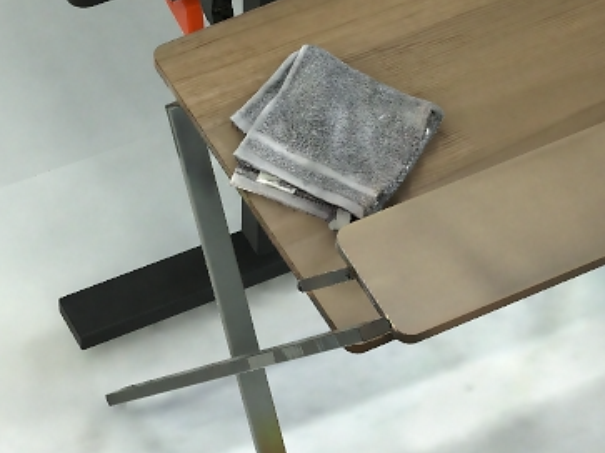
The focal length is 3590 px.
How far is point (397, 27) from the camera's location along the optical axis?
386.1 cm

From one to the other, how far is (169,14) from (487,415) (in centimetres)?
76.9

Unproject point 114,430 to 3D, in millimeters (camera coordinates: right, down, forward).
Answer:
(-230, 249, 4385)

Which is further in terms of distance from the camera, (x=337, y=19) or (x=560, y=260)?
(x=337, y=19)

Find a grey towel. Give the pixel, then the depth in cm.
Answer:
(304, 142), 372.4 cm

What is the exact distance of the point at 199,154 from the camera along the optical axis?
12.597 feet

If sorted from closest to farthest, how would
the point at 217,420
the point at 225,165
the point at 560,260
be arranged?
the point at 560,260, the point at 225,165, the point at 217,420

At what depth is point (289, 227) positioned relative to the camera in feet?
12.090

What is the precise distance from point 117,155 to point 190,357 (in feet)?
1.113

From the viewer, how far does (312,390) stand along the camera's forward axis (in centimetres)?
443.2

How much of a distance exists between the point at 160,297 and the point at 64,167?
283 millimetres

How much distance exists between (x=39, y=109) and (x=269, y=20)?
901mm

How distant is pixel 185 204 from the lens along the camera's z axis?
15.130ft

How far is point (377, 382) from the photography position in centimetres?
444.3

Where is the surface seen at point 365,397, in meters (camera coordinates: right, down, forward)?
(0.078, 0.210, 4.428)

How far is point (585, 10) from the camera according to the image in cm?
388.5

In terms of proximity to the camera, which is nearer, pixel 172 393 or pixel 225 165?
pixel 225 165

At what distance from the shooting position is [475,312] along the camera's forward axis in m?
3.470
